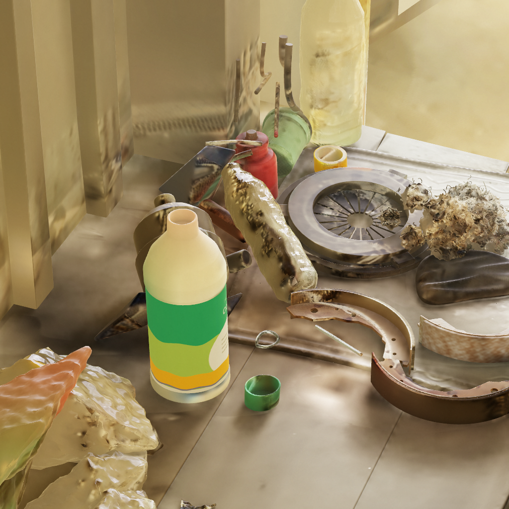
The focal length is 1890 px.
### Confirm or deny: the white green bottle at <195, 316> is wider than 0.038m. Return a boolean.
true

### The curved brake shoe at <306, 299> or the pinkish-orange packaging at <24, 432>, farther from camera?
the curved brake shoe

